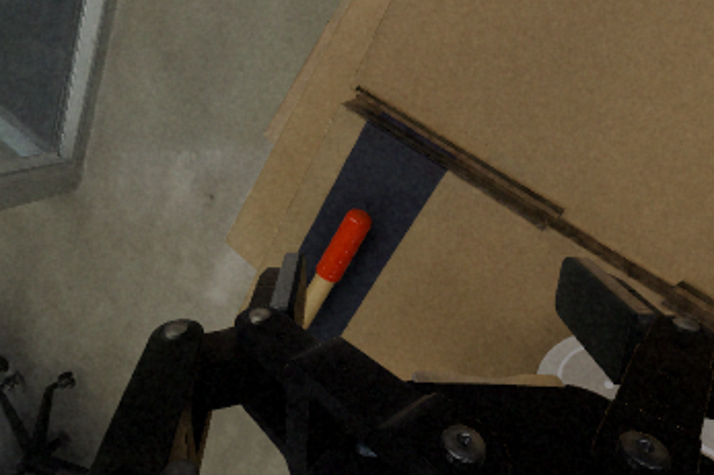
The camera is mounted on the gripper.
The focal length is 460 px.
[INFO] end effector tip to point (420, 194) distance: 95 millimetres.
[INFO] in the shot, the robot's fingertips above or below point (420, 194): Below.
